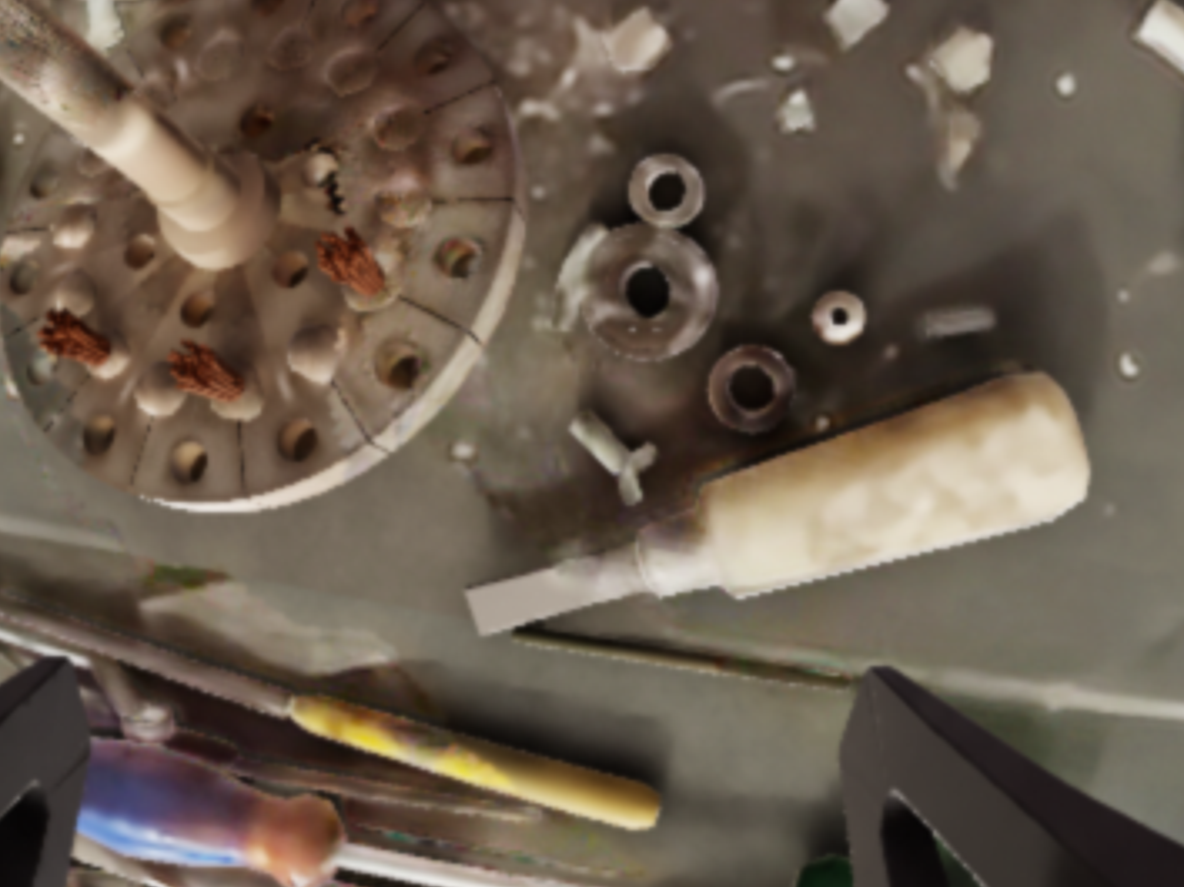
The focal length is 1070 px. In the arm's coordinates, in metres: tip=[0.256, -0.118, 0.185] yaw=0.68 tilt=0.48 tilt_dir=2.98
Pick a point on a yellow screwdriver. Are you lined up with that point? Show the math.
Yellow screwdriver: at (573, 781)
Where the gripper would land: (665, 486)
Offset right in the image ≈ -0.015 m
Offset up in the image ≈ -0.076 m
Image right, in the arm's axes = (cos(yaw), sin(yaw)) = (cos(0.68), sin(0.68)) = (0.778, 0.629)
Image up, in the arm's axes = (-sin(yaw), cos(yaw)) = (-0.629, 0.778)
Move = offset right × image right + offset up × image up = -0.015 × (0.778, 0.629) + (-0.076) × (-0.629, 0.778) = (0.036, -0.069) m
Goal = tip + move = (0.256, -0.118) + (0.036, -0.069) = (0.292, -0.187) m
Length of the move = √(0.036² + (-0.069)²) = 0.078 m
Lined up (within 0.02 m)? 0.078 ≥ 0.02, so no
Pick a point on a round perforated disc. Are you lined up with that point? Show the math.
Round perforated disc: at (148, 135)
Where the gripper would land: (665, 486)
Offset right in the image ≈ -0.089 m
Offset up in the image ≈ 0.072 m
Image right, in the arm's axes = (cos(yaw), sin(yaw)) = (cos(0.68), sin(0.68)) = (0.778, 0.629)
Image up, in the arm's axes = (-sin(yaw), cos(yaw)) = (-0.629, 0.778)
Move = offset right × image right + offset up × image up = -0.089 × (0.778, 0.629) + 0.072 × (-0.629, 0.778) = (-0.115, 0.000) m
Goal = tip + move = (0.256, -0.118) + (-0.115, 0.000) = (0.141, -0.118) m
Length of the move = √((-0.115)² + 0.000²) = 0.115 m
Lined up (within 0.02 m)? 0.115 ≥ 0.02, so no
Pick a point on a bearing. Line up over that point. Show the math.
Bearing: at (653, 333)
Where the gripper would land: (665, 486)
Offset right in the image ≈ -0.003 m
Offset up in the image ≈ 0.036 m
Image right, in the arm's axes = (cos(yaw), sin(yaw)) = (cos(0.68), sin(0.68)) = (0.778, 0.629)
Image up, in the arm's axes = (-sin(yaw), cos(yaw)) = (-0.629, 0.778)
Move = offset right × image right + offset up × image up = -0.003 × (0.778, 0.629) + 0.036 × (-0.629, 0.778) = (-0.025, 0.026) m
Goal = tip + move = (0.256, -0.118) + (-0.025, 0.026) = (0.231, -0.092) m
Length of the move = √((-0.025)² + 0.026²) = 0.036 m
Lined up to begin with (within 0.02 m)? 0.036 ≥ 0.02, so no
